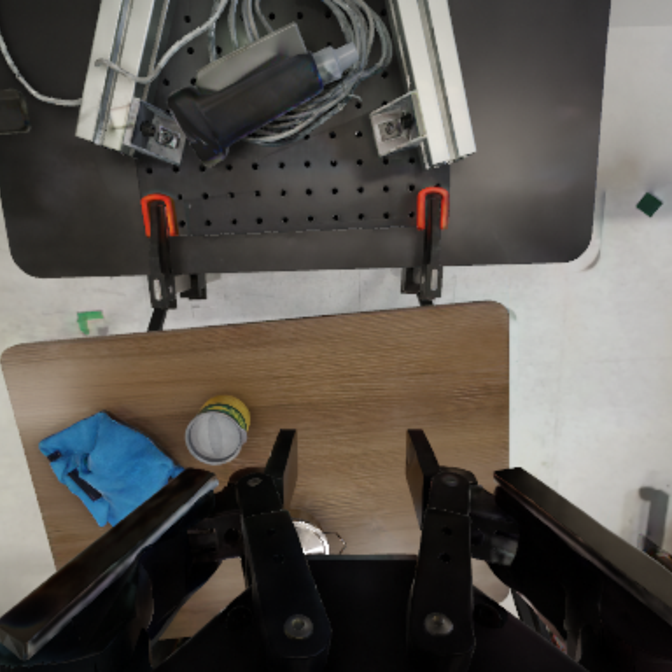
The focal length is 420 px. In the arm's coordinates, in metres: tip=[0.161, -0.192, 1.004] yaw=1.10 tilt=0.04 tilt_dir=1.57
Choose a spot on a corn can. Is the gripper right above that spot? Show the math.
Corn can: pixel (238, 406)
Where the gripper would land: (325, 273)
Offset right in the picture: about -0.113 m
Offset up in the picture: about -0.113 m
Picture right, in the arm's axes = (cos(yaw), sin(yaw)) = (cos(1.10), sin(1.10)) = (0.454, 0.891)
Picture up, in the arm's axes = (-sin(yaw), cos(yaw)) = (-0.891, 0.454)
Move = offset right * picture right + offset up * picture up = -0.113 * (0.454, 0.891) + (-0.113) * (-0.891, 0.454) = (0.049, -0.152) m
Goal = tip + move = (0.161, -0.192) + (0.049, -0.152) = (0.210, -0.344) m
Length of the move = sqrt(0.049^2 + (-0.152)^2) = 0.160 m
Lined up (within 0.02 m)? 0.160 >= 0.02, so no
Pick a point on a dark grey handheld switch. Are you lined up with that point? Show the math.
Dark grey handheld switch: pixel (247, 97)
Where the gripper would land: (325, 273)
Offset right in the picture: about -0.071 m
Offset up in the picture: about 0.199 m
Picture right, in the arm's axes = (cos(yaw), sin(yaw)) = (cos(1.10), sin(1.10)) = (0.454, 0.891)
Picture up, in the arm's axes = (-sin(yaw), cos(yaw)) = (-0.891, 0.454)
Move = offset right * picture right + offset up * picture up = -0.071 * (0.454, 0.891) + 0.199 * (-0.891, 0.454) = (-0.210, 0.027) m
Goal = tip + move = (0.161, -0.192) + (-0.210, 0.027) = (-0.049, -0.165) m
Length of the move = sqrt((-0.210)^2 + 0.027^2) = 0.212 m
Lined up (within 0.02 m)? 0.212 >= 0.02, so no
